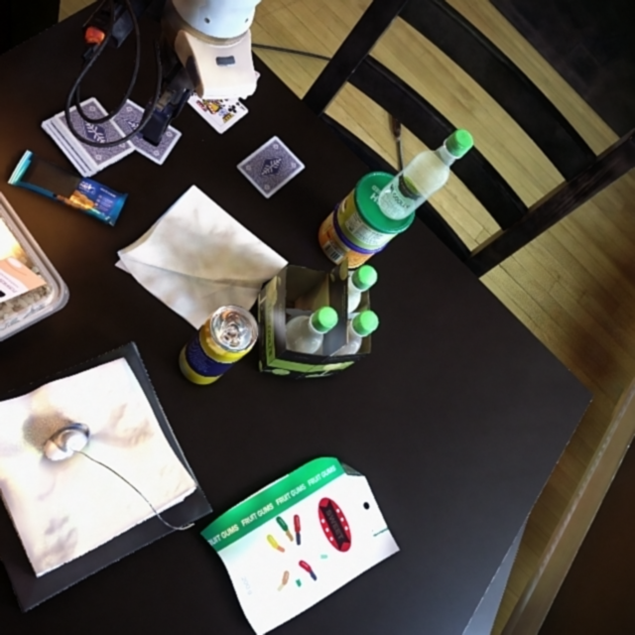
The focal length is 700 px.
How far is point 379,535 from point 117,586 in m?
0.326

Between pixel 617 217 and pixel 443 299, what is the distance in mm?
1645

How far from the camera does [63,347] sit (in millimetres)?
814

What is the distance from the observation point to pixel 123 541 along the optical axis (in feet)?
2.446

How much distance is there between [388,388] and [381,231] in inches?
8.77

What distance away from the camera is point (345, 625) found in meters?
0.843

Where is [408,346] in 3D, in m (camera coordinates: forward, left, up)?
(1.006, -0.131, -0.042)

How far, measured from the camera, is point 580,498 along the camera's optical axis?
1958mm

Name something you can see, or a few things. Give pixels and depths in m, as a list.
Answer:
- green container (349, 223): 0.920 m
- dark chair (364, 76): 1.025 m
- blue snack packet (58, 188): 0.860 m
- bottle (425, 183): 0.816 m
- white folded paper napkin (170, 259): 0.890 m

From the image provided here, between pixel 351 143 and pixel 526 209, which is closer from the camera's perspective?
pixel 526 209

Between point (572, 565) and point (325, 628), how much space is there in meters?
1.171

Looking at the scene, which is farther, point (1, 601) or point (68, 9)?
point (68, 9)

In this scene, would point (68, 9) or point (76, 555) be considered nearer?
point (76, 555)

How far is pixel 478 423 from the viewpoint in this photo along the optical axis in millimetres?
1013

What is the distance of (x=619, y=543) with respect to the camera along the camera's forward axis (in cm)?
170.4

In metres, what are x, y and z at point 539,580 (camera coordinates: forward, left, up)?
(1.818, -0.578, -0.687)

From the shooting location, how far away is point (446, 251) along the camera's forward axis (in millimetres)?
1091

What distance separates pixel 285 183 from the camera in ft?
3.310
